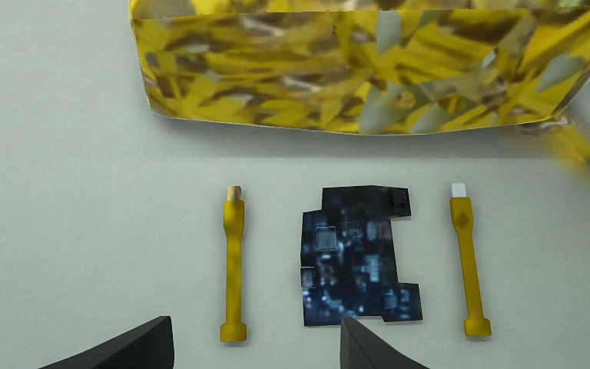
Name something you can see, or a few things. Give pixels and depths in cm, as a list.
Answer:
- dark blue circuit board (359,267): 19.1 cm
- yellow flat cable (466,251): 19.3 cm

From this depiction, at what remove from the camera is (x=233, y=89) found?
0.18 metres

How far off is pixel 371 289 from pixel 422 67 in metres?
0.09

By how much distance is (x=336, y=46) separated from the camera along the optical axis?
16.6cm

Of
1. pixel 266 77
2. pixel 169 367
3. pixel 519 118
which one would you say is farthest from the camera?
pixel 519 118

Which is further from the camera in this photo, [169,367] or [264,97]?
[264,97]

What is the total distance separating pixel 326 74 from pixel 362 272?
0.281 ft

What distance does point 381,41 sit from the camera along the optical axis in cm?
16.4

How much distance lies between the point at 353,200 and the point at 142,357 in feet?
0.42

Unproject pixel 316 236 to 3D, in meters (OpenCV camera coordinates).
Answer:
(0.010, 0.023, 0.193)

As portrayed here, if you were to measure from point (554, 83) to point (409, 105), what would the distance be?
0.06 m

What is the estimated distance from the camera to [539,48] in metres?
0.17

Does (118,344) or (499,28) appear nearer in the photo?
(118,344)

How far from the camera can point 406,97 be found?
18.5cm

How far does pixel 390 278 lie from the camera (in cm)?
19.0

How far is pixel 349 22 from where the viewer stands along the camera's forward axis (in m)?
0.16

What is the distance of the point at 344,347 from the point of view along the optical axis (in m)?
0.11

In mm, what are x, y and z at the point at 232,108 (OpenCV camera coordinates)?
(-28, -34, 194)
